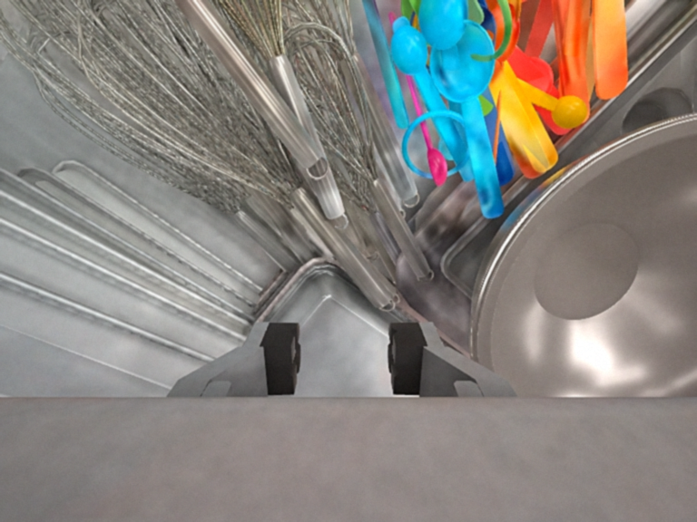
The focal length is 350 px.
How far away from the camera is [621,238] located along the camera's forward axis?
0.30 meters

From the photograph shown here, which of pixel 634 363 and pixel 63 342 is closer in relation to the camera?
pixel 63 342

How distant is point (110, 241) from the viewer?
0.888ft

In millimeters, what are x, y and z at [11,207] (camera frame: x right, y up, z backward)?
(-213, 34, -219)

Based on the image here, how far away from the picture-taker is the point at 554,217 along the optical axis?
0.28 m

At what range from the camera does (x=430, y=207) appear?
32.9cm

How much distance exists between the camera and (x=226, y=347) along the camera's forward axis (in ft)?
0.82

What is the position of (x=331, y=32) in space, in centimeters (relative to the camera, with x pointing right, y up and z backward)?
(-1.0, 14.2, -21.5)

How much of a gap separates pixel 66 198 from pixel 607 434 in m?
0.36

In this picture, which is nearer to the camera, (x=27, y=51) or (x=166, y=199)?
(x=27, y=51)

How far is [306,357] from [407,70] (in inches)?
8.51

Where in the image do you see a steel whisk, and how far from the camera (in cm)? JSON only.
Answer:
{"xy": [244, 70], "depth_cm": 17.6}

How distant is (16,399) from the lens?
7.0cm

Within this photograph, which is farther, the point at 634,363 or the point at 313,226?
the point at 634,363

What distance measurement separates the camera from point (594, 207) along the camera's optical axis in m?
0.28

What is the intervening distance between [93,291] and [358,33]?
0.28 metres

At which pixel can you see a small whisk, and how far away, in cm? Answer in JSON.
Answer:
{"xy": [373, 182], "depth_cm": 26.3}

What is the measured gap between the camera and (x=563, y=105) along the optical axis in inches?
10.30

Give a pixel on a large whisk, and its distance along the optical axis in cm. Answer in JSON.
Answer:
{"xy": [299, 198], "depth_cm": 23.8}

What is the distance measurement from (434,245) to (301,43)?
19.3cm

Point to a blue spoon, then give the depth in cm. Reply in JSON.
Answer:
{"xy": [448, 25], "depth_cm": 20.2}
